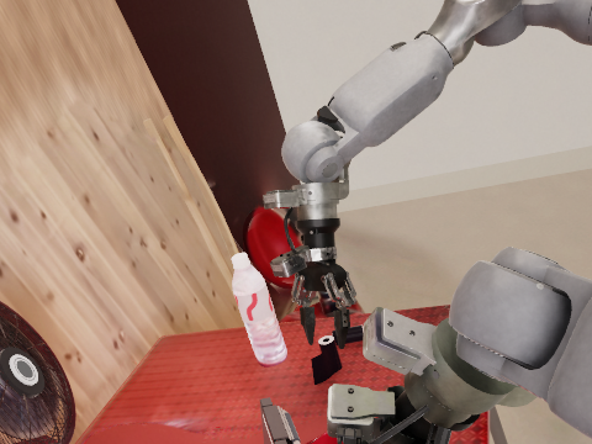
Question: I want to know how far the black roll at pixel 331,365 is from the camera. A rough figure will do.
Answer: 1.15 m.

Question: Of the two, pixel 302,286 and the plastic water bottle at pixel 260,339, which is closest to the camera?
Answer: Pixel 302,286.

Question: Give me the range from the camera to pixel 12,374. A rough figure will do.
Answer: 0.88 m.

